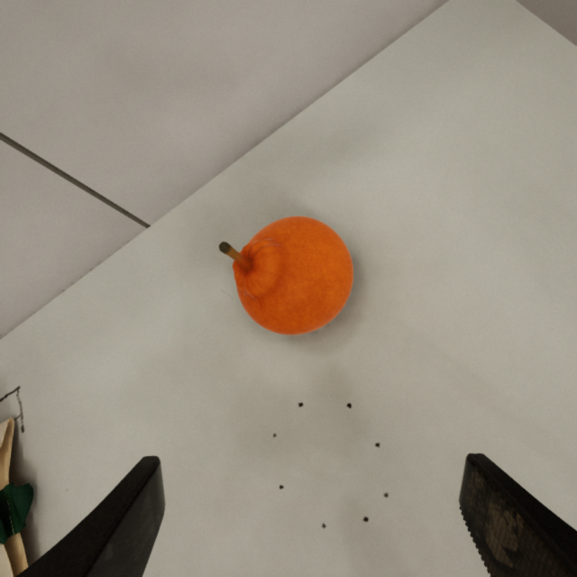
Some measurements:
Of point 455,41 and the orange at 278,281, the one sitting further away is point 455,41.
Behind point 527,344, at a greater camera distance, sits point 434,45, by 7 centimeters.
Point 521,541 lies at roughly 9 centimeters from the camera.
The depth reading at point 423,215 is 27 centimeters.
